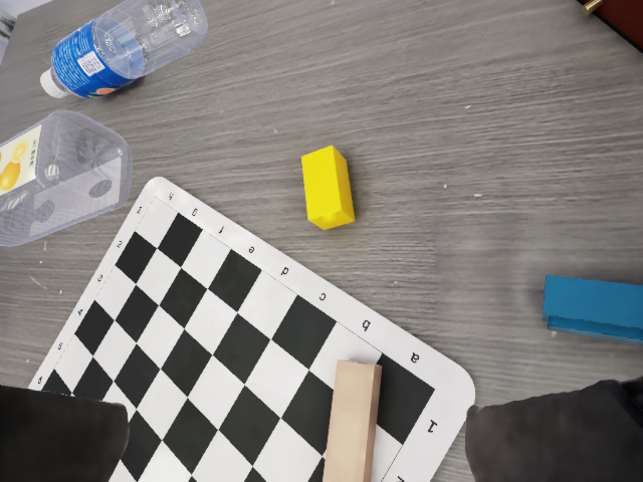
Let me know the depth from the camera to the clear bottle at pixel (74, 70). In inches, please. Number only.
16.9

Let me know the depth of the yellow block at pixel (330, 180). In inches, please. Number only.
11.4

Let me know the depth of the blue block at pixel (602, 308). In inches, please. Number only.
7.7

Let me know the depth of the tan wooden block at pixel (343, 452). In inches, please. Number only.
9.7

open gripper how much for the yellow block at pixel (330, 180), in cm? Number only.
3.2

